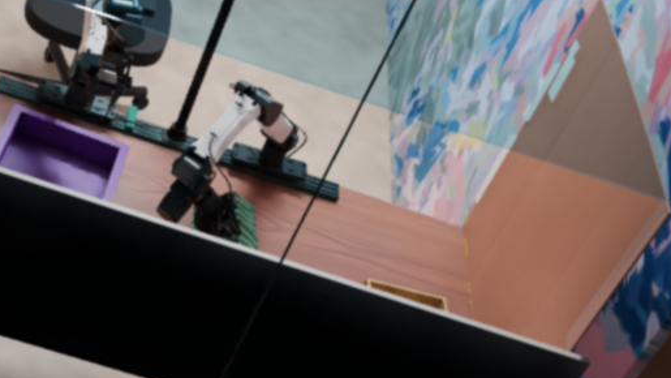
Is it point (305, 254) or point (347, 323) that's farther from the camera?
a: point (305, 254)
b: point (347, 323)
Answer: a: point (305, 254)
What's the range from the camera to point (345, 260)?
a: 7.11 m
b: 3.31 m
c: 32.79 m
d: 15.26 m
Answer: b: 3.31 m
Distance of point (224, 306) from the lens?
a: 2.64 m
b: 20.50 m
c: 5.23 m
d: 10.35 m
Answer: a: 2.64 m
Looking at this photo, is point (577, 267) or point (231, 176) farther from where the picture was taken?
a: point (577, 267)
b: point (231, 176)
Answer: b: point (231, 176)
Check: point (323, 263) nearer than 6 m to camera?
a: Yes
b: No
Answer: a: Yes
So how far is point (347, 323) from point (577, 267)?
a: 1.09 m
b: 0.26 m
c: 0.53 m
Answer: c: 0.53 m
